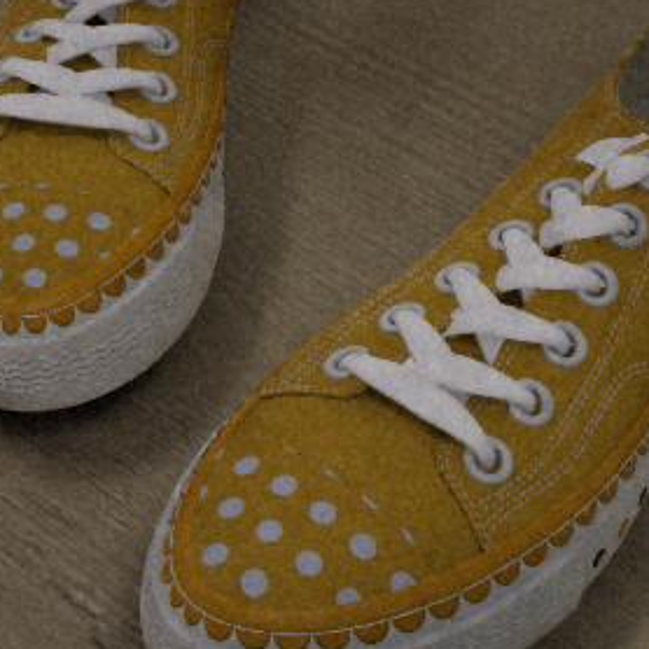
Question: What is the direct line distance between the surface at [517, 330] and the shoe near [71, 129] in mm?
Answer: approx. 136 mm

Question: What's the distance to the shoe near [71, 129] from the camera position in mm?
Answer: approx. 466 mm

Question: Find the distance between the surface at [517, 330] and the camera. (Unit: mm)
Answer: approx. 407 mm

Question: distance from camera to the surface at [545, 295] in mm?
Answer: approx. 415 mm

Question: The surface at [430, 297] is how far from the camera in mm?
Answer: approx. 423 mm

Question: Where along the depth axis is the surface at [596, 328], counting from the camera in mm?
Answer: approx. 415 mm

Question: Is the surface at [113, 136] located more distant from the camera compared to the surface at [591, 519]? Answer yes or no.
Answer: yes

